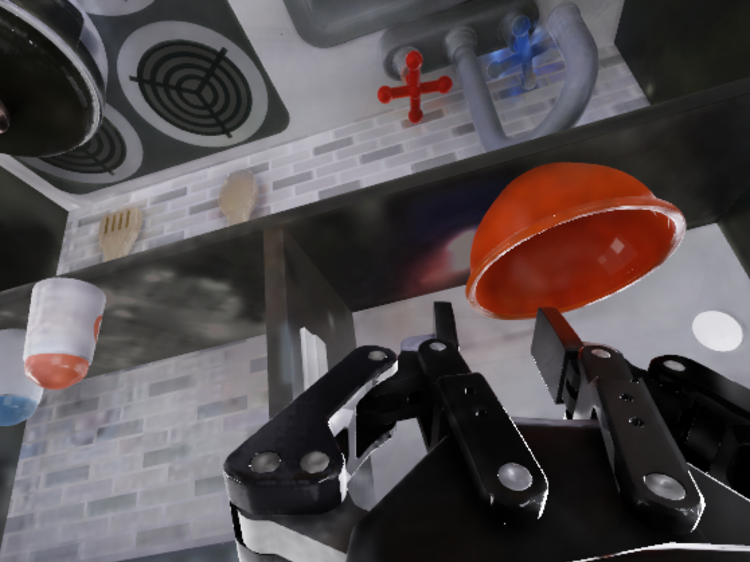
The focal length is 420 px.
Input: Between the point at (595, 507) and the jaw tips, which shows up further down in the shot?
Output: In the shot, the point at (595, 507) appears further down.
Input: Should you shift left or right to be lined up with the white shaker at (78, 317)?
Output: Should be left.
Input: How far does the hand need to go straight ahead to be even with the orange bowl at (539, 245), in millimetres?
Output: 111 millimetres ahead.
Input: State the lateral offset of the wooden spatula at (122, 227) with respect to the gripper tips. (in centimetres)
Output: Looks like 32.5 centimetres to the left.
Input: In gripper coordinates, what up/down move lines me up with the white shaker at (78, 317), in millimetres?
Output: The gripper should go 23 millimetres down.
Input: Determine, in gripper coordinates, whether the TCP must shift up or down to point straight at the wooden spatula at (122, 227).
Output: Move the gripper down.
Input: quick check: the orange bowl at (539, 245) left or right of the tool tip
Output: Right!
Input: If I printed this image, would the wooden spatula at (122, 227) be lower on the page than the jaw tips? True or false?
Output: False.
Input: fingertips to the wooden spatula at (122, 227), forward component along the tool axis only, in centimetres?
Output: The wooden spatula at (122, 227) is 25.6 centimetres ahead.
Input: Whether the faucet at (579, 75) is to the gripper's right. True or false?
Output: True
